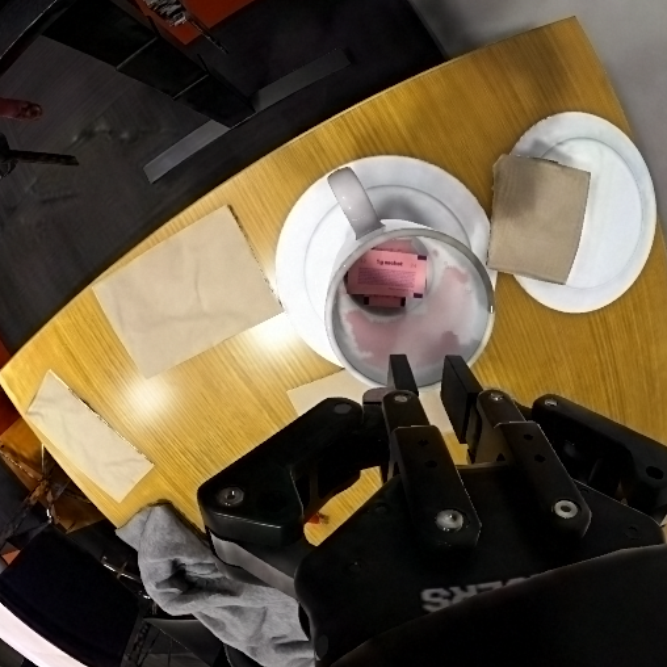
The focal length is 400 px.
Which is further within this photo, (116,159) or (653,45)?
(116,159)

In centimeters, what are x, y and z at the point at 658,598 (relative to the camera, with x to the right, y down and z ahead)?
(3.5, 3.0, 2.6)

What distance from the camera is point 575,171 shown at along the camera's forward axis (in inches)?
10.81

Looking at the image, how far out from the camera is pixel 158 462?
0.399 metres

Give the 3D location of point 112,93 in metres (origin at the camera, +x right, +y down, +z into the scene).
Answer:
(-0.684, -0.715, 0.917)

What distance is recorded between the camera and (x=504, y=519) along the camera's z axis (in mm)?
73

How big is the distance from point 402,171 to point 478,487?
26.4cm

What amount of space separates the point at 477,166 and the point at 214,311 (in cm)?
25.6

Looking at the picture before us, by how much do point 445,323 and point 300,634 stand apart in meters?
0.546

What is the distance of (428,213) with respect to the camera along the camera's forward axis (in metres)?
0.294

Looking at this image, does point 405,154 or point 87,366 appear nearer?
point 405,154

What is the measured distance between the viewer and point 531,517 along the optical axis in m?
0.071

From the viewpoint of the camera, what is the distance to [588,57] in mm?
245

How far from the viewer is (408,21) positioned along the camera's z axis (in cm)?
84.5

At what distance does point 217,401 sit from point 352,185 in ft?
0.845

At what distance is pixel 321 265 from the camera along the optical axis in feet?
1.017

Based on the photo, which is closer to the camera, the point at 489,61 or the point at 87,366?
the point at 489,61
